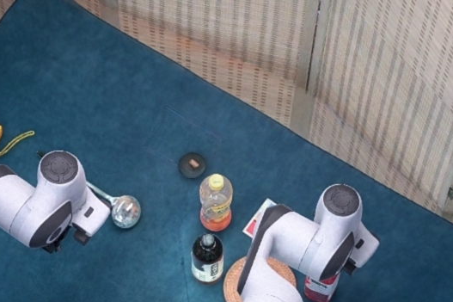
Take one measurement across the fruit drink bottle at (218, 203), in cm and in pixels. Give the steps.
Actual size ≈ 5.9 cm
Edges: (202, 203), (230, 203)
Size in the image = 230 − 202 = 28 px
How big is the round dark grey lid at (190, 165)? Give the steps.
Actual size ≈ 6.1 cm
Edges: (177, 165), (206, 165)
Size in the image = 206 − 177 = 29 px
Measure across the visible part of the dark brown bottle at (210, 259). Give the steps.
Actual size ≈ 6.6 cm
Edges: (191, 259), (223, 259)
Size in the image = 223 − 191 = 32 px
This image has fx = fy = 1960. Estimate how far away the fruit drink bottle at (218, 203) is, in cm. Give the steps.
Depth = focal length × actual size ÷ size in the image = 1960 × 5.9 ÷ 28 = 413.0 cm
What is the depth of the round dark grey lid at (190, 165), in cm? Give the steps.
Depth = focal length × actual size ÷ size in the image = 1960 × 6.1 ÷ 29 = 412.3 cm
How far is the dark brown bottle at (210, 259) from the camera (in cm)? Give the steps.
Depth = focal length × actual size ÷ size in the image = 1960 × 6.6 ÷ 32 = 404.2 cm
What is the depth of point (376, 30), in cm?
404.4
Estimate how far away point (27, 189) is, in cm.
357.4
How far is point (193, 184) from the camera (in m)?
4.236
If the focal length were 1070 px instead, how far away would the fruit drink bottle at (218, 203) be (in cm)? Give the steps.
Depth = focal length × actual size ÷ size in the image = 1070 × 5.9 ÷ 28 = 225.5 cm
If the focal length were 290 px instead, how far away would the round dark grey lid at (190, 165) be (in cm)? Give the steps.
Depth = focal length × actual size ÷ size in the image = 290 × 6.1 ÷ 29 = 61.0 cm
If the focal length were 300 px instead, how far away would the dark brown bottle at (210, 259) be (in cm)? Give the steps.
Depth = focal length × actual size ÷ size in the image = 300 × 6.6 ÷ 32 = 61.9 cm
